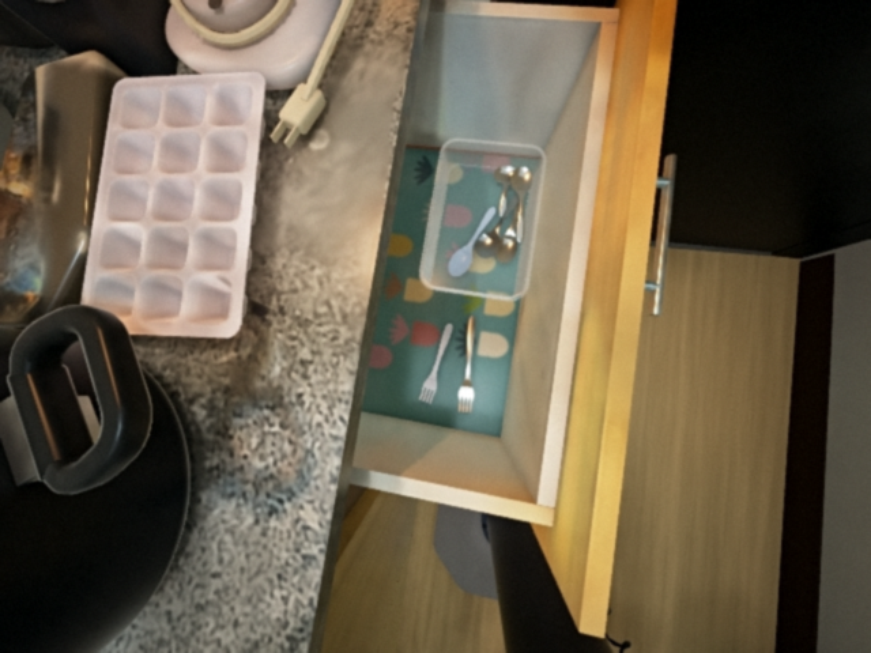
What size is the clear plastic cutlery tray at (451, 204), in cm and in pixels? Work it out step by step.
Actual span: about 27.3 cm
Opposite edges: (471, 295), (493, 141)
Apparent span = sqrt((493 - 471)^2 + (295 - 141)^2) = 156 px
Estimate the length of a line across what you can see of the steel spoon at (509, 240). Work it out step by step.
Actual span: about 11.4 cm
Opposite edges: (503, 263), (519, 205)
Apparent span = sqrt((519 - 503)^2 + (263 - 205)^2) = 60 px
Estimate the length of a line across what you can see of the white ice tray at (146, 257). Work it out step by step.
Actual span: about 19.0 cm
Opposite edges: (160, 335), (186, 75)
Apparent span = sqrt((186 - 160)^2 + (335 - 75)^2) = 261 px
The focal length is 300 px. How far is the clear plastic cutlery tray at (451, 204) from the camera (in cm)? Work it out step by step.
Distance = focal length * actual span / apparent span = 300 * 27.3 / 156 = 52.5 cm
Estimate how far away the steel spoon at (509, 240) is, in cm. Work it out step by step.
Distance = focal length * actual span / apparent span = 300 * 11.4 / 60 = 57.0 cm
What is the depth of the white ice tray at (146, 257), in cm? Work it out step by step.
Distance = focal length * actual span / apparent span = 300 * 19.0 / 261 = 21.8 cm
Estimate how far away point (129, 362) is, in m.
0.12
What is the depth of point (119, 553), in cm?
16.2
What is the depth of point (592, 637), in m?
0.47
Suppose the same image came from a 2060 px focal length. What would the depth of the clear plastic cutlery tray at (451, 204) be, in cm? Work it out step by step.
Distance = focal length * actual span / apparent span = 2060 * 27.3 / 156 = 360.5 cm
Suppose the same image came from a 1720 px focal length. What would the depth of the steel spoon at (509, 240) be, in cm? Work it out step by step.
Distance = focal length * actual span / apparent span = 1720 * 11.4 / 60 = 326.8 cm
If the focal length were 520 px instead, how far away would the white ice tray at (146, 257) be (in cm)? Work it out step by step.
Distance = focal length * actual span / apparent span = 520 * 19.0 / 261 = 37.9 cm
